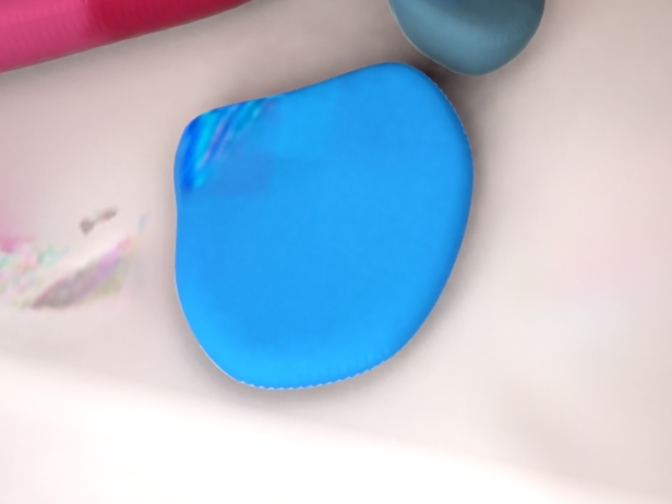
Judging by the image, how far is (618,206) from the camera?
1.474 feet

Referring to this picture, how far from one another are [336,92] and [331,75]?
0.050 m

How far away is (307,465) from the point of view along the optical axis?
1.307 ft

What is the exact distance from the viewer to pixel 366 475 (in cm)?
39.5

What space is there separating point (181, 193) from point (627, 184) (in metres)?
0.181

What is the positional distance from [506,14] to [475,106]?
43 mm

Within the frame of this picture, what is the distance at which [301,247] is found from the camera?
1.353 feet

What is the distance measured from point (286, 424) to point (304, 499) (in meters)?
0.033

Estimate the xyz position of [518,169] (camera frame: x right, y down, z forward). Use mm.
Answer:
(76, -34, 461)

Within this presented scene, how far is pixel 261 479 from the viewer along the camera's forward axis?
40.9 centimetres

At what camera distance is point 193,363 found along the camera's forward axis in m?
0.413

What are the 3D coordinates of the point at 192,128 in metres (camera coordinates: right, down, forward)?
(-0.057, -0.049, 0.441)

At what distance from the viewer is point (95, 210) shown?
1.486ft

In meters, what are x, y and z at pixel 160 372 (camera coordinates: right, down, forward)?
(-0.065, 0.045, 0.411)

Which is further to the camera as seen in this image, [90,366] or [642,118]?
[642,118]

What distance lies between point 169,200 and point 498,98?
5.84 inches

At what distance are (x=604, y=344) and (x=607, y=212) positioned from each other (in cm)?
6.1

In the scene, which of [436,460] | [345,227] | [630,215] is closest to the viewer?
[436,460]

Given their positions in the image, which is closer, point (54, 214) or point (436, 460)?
point (436, 460)

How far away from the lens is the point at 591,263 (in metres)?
0.434

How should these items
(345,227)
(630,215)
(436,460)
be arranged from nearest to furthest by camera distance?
(436,460)
(345,227)
(630,215)

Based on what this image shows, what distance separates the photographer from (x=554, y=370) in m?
0.409
